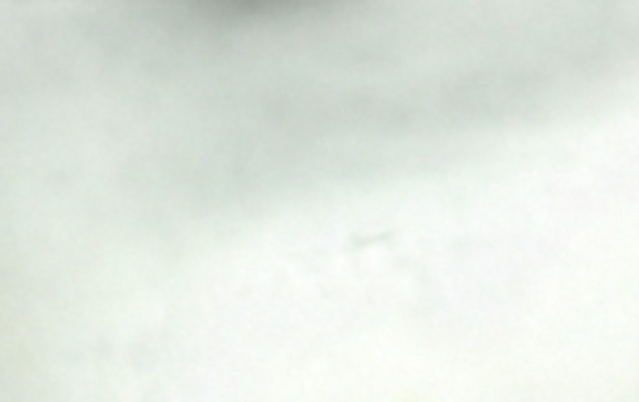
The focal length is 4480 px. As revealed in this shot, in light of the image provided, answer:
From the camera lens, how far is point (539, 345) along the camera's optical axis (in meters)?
0.47

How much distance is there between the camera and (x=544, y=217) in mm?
480

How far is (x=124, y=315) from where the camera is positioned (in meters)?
0.47

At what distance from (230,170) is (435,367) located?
0.108ft

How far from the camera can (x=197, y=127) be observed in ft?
1.60

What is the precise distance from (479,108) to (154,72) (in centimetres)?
3.6

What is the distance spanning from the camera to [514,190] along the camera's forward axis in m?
0.48

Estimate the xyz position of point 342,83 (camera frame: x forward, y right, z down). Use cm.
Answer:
(48.9, 0.3, -1.3)

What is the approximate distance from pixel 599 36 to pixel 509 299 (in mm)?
35

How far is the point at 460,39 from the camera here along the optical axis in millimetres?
492

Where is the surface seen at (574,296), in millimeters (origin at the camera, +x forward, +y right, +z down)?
(474, 27, 10)

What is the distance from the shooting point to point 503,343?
0.47 meters

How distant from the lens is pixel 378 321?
0.47 meters

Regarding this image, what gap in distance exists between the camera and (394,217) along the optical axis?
18.88 inches

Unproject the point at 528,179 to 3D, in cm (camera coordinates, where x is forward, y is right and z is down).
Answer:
(48.2, 2.3, -0.2)
